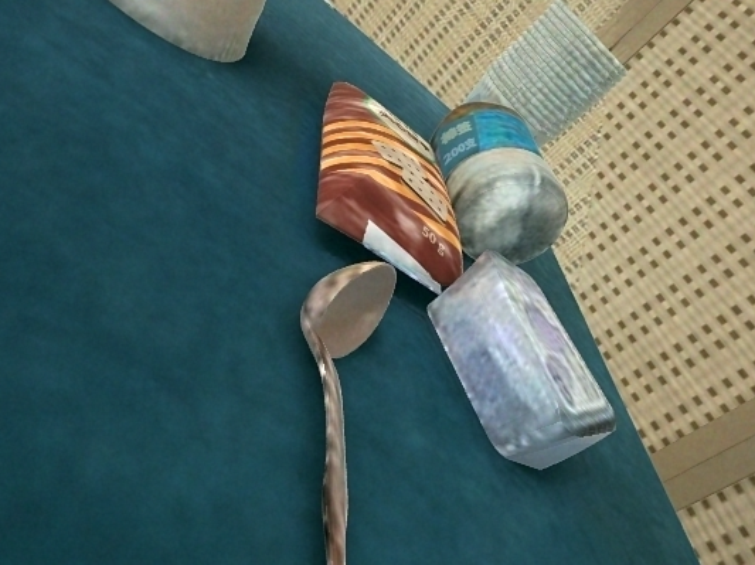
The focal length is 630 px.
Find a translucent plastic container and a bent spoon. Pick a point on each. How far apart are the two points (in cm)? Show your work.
Translucent plastic container: at (557, 401), depth ≈ 25.2 cm
Bent spoon: at (352, 288), depth ≈ 24.9 cm
Difference in the image plane ≈ 9.3 cm
Depth difference = 25.2 − 24.9 = 0.3 cm
Straight-line distance = √(difference in the image plane² + depth difference²) = √(9.3² + 0.3²) = 9.3 cm
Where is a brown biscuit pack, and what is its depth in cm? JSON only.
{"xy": [387, 167], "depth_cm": 31.0}
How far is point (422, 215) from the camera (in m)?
0.311
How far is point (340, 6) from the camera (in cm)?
107.5
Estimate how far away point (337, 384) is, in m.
0.211
